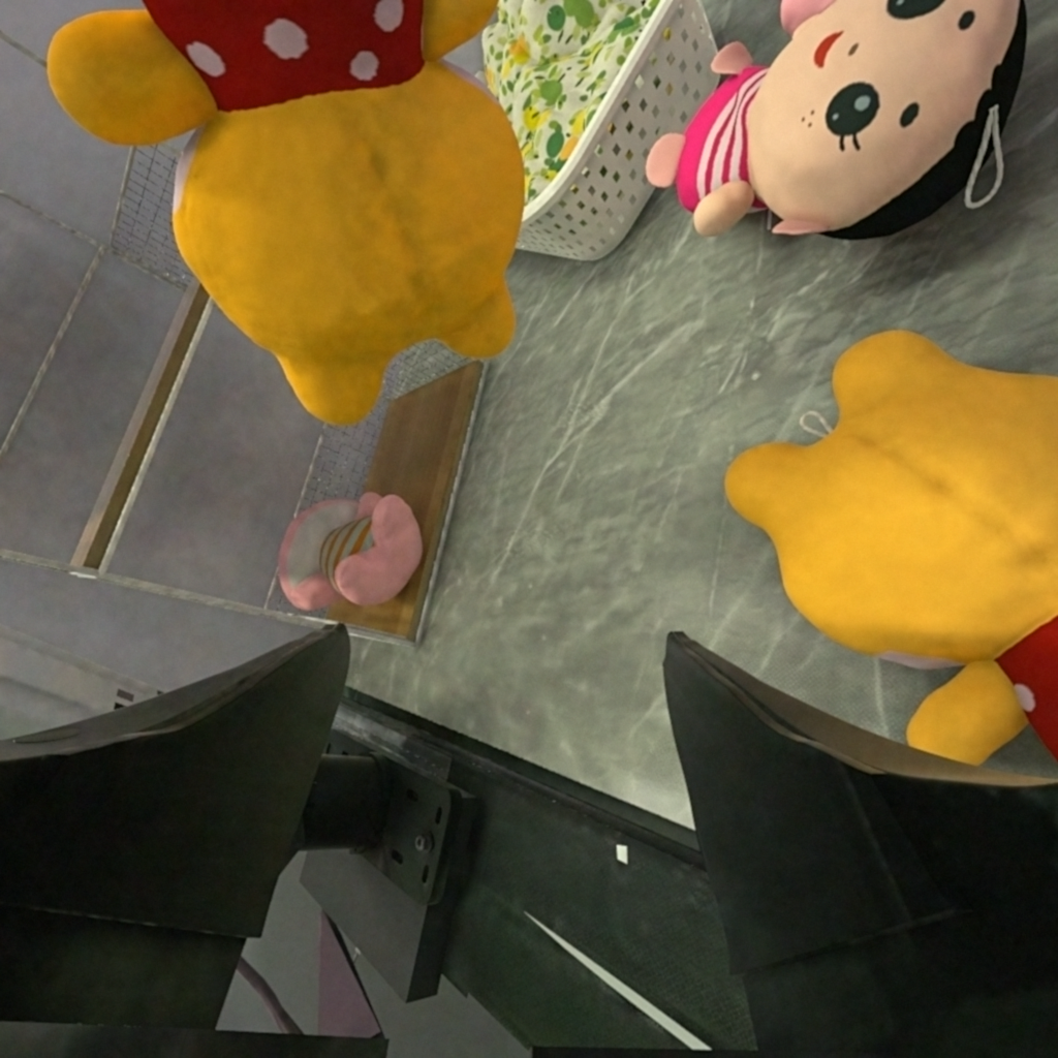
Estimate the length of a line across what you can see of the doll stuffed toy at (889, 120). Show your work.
Physical size ≈ 16.3 cm
Opposite edges: (692, 120), (1007, 120)
Size in the image = 1007 - 692 = 315 px
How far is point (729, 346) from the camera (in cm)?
34.9
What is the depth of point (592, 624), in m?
0.36
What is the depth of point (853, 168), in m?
0.24
